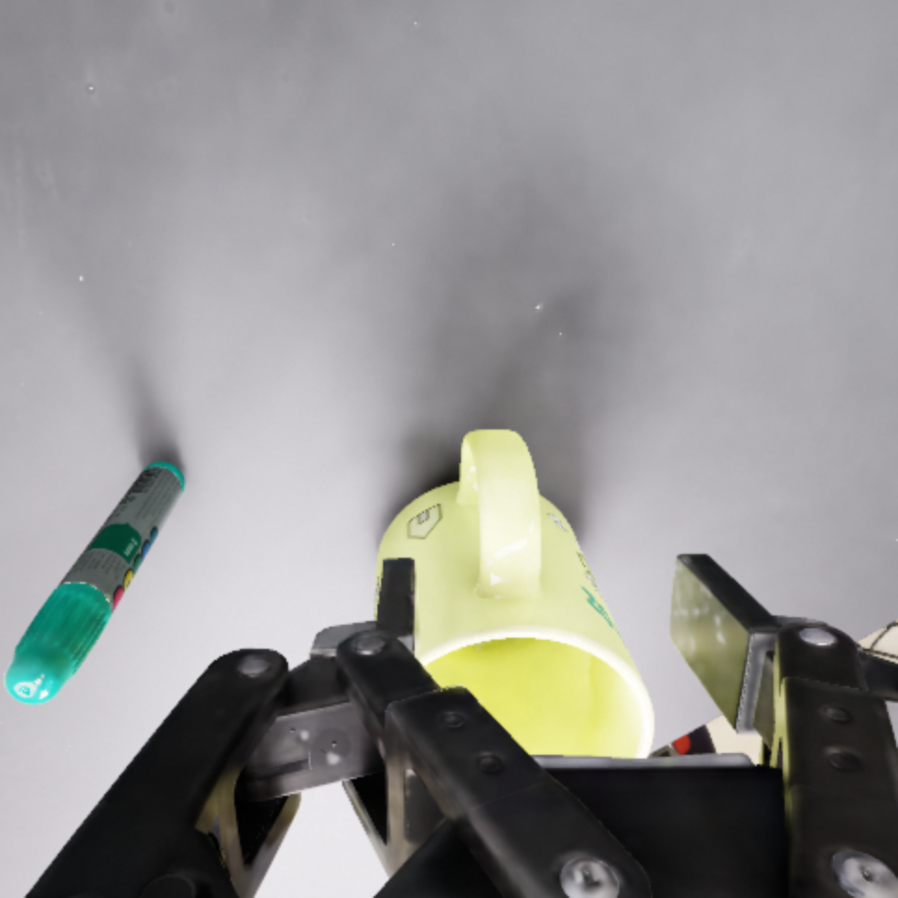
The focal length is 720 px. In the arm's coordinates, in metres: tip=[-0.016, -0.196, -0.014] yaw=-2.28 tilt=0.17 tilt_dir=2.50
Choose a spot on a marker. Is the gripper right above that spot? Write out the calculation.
Marker: at (136, 527)
Spot straight below the gripper: (515, 513)
Gap right in the image ≈ -0.119 m
Gap up in the image ≈ -0.016 m
Image right, in the arm's axes = (cos(yaw), sin(yaw)) = (cos(-2.28), sin(-2.28)) = (-0.651, -0.759)
Image up, in the arm's axes = (-sin(yaw), cos(yaw)) = (0.759, -0.651)
Move = gap right × image right + gap up × image up = -0.119 × (-0.651, -0.759) + (-0.016) × (0.759, -0.651) = (0.065, 0.101) m
Target = tip + move = (-0.016, -0.196) + (0.065, 0.101) = (0.049, -0.095) m
Distance to move = √(0.065² + 0.101²) = 0.120 m
Lined up (within 0.02 m)? 0.120 ≥ 0.02, so no
